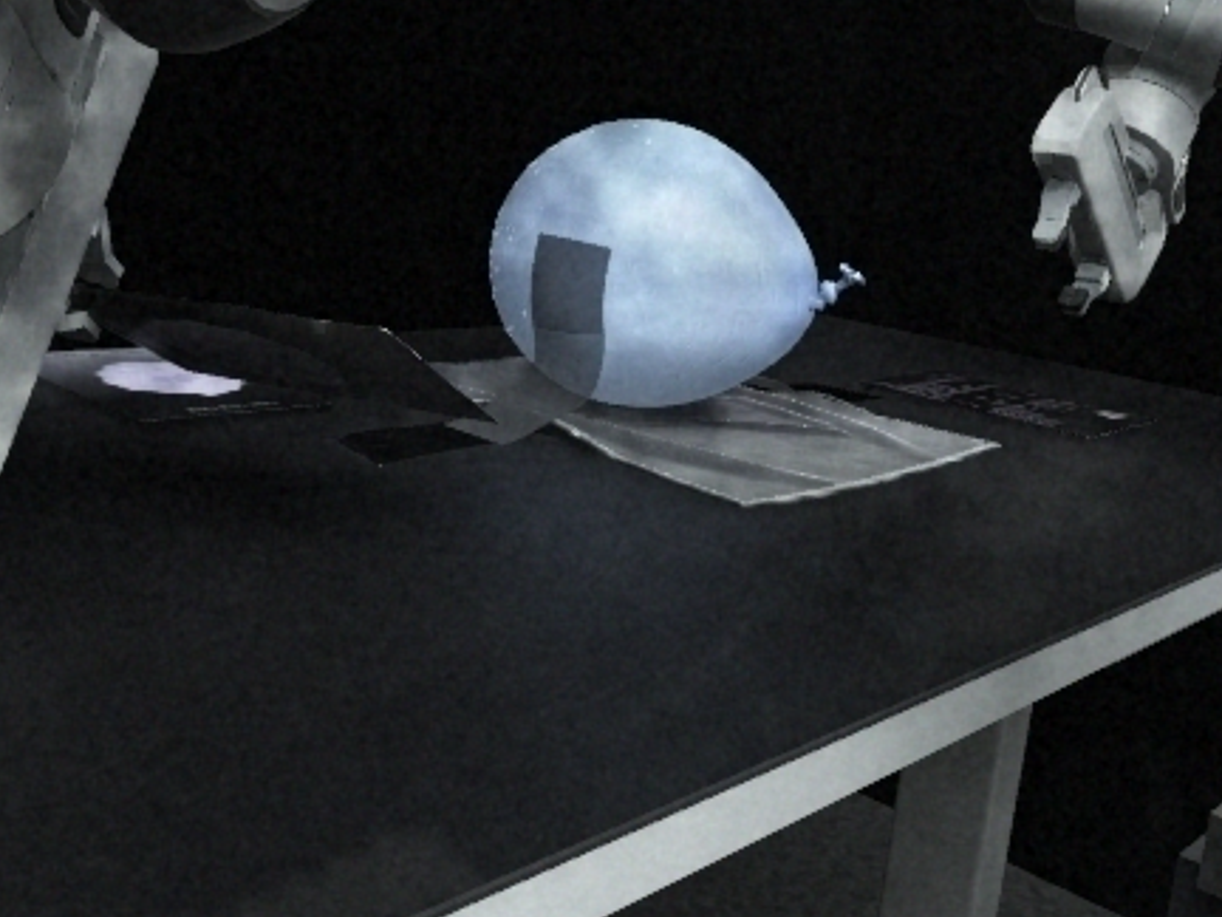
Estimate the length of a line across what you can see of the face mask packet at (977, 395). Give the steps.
Actual span: about 17.4 cm
Edge pixels: (892, 376), (1122, 429)
Span in pixels = sqrt((1122 - 892)^2 + (429 - 376)^2) = 236 px
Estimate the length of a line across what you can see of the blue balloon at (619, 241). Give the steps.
Actual span: about 18.5 cm
Edge pixels: (536, 158), (753, 376)
Span in pixels = sqrt((753 - 536)^2 + (376 - 158)^2) = 308 px
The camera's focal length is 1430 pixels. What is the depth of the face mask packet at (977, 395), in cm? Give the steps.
Depth = focal length * actual span / span in pixels = 1430 * 17.4 / 236 = 105.4 cm
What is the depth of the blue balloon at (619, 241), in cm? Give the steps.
Depth = focal length * actual span / span in pixels = 1430 * 18.5 / 308 = 85.9 cm
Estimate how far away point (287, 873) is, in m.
0.345
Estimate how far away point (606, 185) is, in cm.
83.2
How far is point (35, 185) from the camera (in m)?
0.468
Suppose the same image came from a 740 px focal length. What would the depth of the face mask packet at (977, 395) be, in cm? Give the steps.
Depth = focal length * actual span / span in pixels = 740 * 17.4 / 236 = 54.6 cm
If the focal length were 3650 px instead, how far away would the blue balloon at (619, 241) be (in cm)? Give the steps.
Depth = focal length * actual span / span in pixels = 3650 * 18.5 / 308 = 219.2 cm
